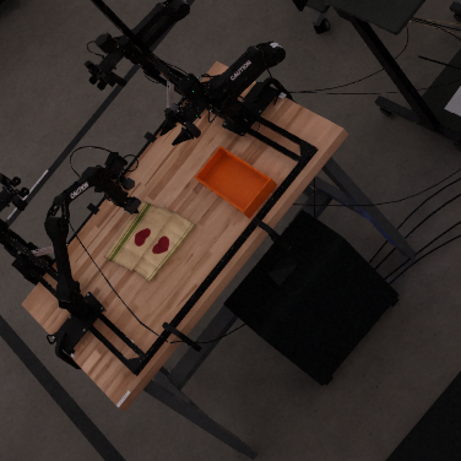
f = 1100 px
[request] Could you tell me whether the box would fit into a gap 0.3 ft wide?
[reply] No
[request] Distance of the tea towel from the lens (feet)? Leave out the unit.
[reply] 13.3
